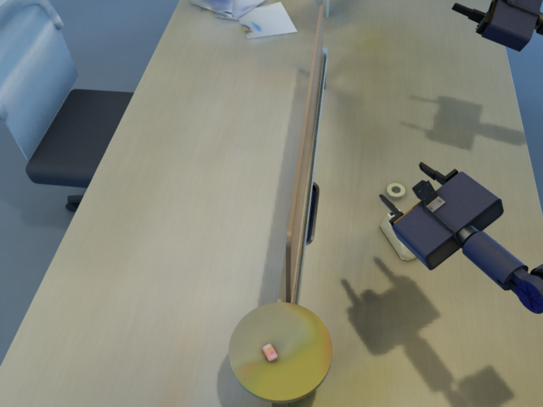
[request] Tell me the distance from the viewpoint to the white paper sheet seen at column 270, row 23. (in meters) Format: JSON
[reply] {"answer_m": 1.87}
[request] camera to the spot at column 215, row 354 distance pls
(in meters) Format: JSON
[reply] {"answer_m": 1.11}
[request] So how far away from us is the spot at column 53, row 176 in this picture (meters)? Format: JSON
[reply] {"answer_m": 1.81}
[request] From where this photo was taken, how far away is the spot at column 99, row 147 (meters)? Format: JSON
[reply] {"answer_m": 1.85}
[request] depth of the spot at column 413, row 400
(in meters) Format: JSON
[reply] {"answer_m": 1.03}
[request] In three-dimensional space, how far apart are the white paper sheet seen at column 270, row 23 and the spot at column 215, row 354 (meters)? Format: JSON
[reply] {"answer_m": 1.24}
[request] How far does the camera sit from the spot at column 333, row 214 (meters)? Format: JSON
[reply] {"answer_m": 1.33}
